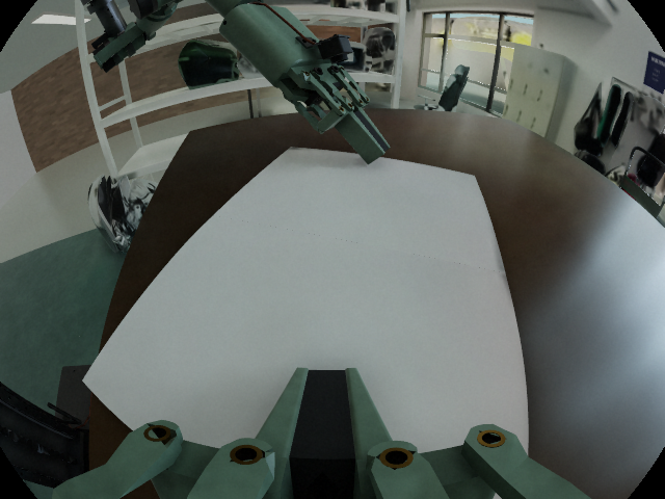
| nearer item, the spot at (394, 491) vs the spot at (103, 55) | the spot at (394, 491) |
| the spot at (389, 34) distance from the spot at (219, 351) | 197.2 cm |
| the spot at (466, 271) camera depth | 14.9 cm |
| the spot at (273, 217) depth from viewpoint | 19.0 cm |
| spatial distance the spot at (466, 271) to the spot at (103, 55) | 66.4 cm |
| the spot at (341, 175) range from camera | 24.2 cm |
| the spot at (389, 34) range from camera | 134.3 cm |
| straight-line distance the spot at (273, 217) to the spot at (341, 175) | 8.6 cm |
